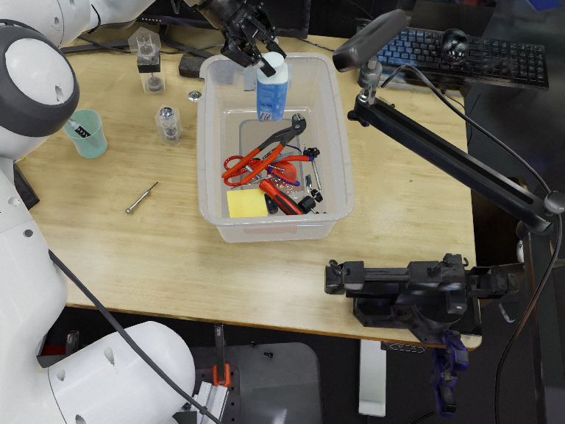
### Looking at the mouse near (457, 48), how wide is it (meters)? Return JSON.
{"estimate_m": 0.06}

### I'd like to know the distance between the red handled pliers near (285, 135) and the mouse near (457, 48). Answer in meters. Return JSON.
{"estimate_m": 0.43}

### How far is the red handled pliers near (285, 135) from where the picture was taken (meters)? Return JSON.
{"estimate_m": 1.19}

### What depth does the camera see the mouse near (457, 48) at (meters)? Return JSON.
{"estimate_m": 1.23}

